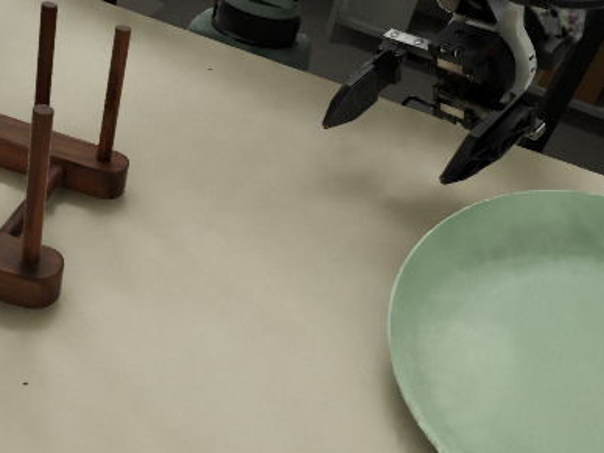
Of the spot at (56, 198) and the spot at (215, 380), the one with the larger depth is the spot at (56, 198).
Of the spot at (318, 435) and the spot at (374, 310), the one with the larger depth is the spot at (374, 310).
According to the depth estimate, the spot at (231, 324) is 35.2 centimetres from the camera.
